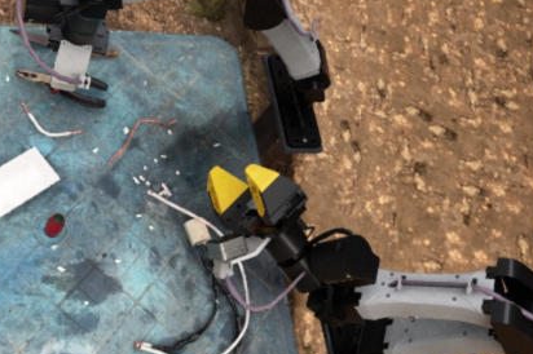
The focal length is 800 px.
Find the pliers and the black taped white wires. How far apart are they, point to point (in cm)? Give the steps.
Pliers: pixel (73, 94), depth ≈ 140.1 cm
Black taped white wires: pixel (214, 282), depth ≈ 133.4 cm
Offset in the image plane ≈ 40.0 cm
Depth offset = 140.1 - 133.4 = 6.7 cm
Straight-line distance = √(offset in the image plane² + depth offset²) = √(40.0² + 6.7²) = 40.6 cm
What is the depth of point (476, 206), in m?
2.145
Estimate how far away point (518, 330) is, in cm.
96.3
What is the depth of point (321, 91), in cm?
141.3
